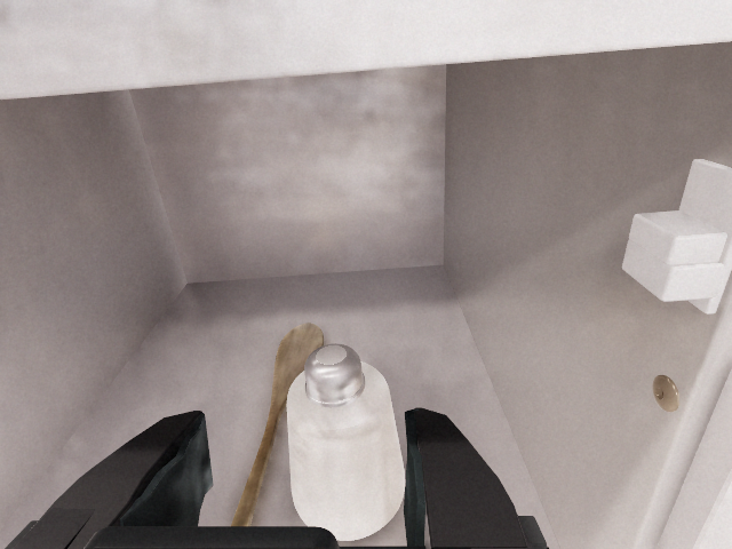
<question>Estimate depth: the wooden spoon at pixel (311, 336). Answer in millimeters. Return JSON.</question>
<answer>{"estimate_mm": 289}</answer>
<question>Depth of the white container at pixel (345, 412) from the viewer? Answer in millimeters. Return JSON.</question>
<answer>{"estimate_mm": 151}</answer>
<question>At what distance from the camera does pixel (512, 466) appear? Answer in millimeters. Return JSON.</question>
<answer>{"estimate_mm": 195}</answer>
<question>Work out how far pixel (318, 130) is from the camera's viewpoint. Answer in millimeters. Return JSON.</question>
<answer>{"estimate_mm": 325}</answer>
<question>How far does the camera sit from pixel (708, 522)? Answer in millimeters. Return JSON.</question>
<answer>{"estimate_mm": 92}</answer>
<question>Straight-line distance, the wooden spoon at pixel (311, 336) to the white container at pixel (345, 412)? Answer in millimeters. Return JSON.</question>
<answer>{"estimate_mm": 141}</answer>
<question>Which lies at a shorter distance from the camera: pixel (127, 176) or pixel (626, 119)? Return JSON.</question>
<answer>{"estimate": "pixel (626, 119)"}</answer>
